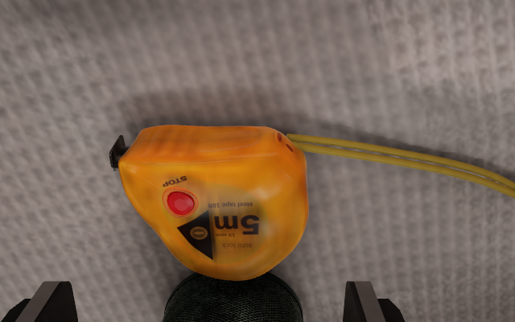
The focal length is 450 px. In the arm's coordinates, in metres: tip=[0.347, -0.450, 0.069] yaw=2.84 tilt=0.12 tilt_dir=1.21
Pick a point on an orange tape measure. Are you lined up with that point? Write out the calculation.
Orange tape measure: at (241, 202)
Where the gripper would land: (221, 217)
Gap right in the image ≈ 0.008 m
Gap up in the image ≈ 0.008 m
Image right, in the arm's axes = (cos(yaw), sin(yaw)) = (cos(2.84), sin(2.84)) = (-0.955, 0.297)
Image up, in the arm's axes = (-sin(yaw), cos(yaw)) = (-0.297, -0.955)
Move = gap right · image right + gap up · image up = 0.008 · (-0.955, 0.297) + 0.008 · (-0.297, -0.955) = (-0.010, -0.005) m
Goal = tip + move = (0.347, -0.450) + (-0.010, -0.005) = (0.337, -0.455) m
Distance to move = √((-0.010)² + (-0.005)²) = 0.011 m
Lined up (within 0.02 m)? 0.011 < 0.02, so yes
